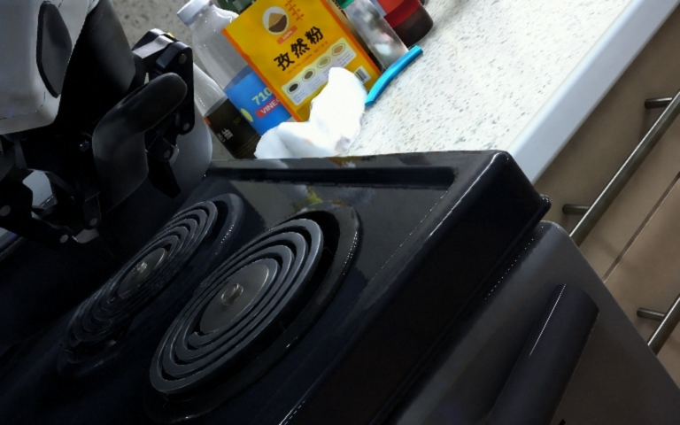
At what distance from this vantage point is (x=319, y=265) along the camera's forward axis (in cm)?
43.6

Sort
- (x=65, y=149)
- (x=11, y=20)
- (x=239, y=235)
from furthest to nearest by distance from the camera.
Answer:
(x=239, y=235) > (x=65, y=149) > (x=11, y=20)

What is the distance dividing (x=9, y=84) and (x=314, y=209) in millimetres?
286

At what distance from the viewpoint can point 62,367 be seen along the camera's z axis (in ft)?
2.03

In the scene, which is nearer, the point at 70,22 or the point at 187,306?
the point at 70,22

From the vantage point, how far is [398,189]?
436 mm

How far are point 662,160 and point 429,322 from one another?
0.37 metres

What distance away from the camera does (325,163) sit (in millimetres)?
546

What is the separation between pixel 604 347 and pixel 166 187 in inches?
10.93

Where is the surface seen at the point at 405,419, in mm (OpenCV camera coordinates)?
(32, 101, 337)

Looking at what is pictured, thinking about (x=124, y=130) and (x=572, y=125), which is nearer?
(x=124, y=130)

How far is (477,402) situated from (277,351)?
109mm

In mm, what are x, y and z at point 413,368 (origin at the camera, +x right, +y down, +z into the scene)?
(36, 77, 339)

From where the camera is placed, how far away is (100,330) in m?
0.59

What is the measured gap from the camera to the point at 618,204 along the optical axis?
584mm

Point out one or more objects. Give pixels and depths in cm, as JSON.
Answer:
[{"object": "crumpled white paper towel", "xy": [334, 128], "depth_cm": 74.5}, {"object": "clear vinegar bottle", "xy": [251, 102], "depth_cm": 83.7}, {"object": "curved blue utensil", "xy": [384, 78], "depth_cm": 81.0}]

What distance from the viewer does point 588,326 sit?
0.36m

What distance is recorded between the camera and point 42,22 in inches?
9.33
